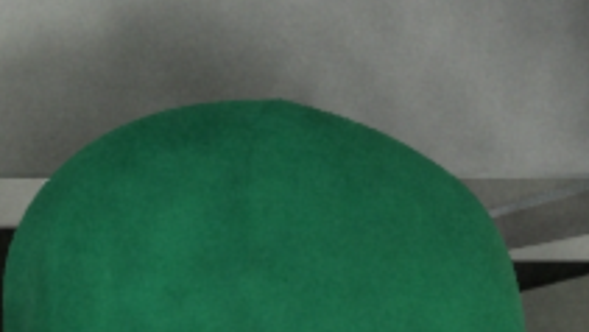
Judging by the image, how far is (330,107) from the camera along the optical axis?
0.211m

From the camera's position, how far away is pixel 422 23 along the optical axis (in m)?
0.216

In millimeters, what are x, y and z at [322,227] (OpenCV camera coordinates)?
(3, 6, 119)

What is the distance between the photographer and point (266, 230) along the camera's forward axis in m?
0.117

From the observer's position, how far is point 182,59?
0.209 m

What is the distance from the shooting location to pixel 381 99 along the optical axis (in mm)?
213

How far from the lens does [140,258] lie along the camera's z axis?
116mm

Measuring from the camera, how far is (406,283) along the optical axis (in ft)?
0.390

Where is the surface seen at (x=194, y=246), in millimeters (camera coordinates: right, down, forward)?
(-10, 8, 116)

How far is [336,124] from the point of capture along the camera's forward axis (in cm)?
13.5

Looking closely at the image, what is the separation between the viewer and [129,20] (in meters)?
0.208
